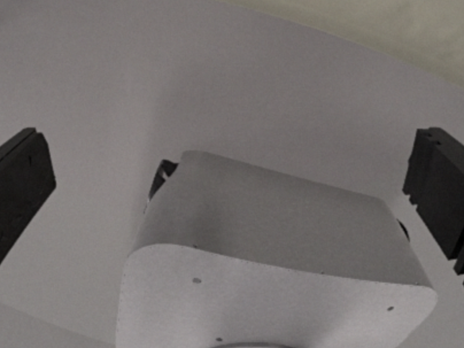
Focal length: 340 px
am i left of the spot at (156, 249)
no

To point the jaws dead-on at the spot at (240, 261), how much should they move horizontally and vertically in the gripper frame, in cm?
0.4 to the left, 29.4 down

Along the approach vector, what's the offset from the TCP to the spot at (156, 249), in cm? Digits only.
25.4

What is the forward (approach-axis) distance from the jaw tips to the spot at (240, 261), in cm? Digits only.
25.3

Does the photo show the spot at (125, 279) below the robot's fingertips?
yes

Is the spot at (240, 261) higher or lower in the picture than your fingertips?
lower

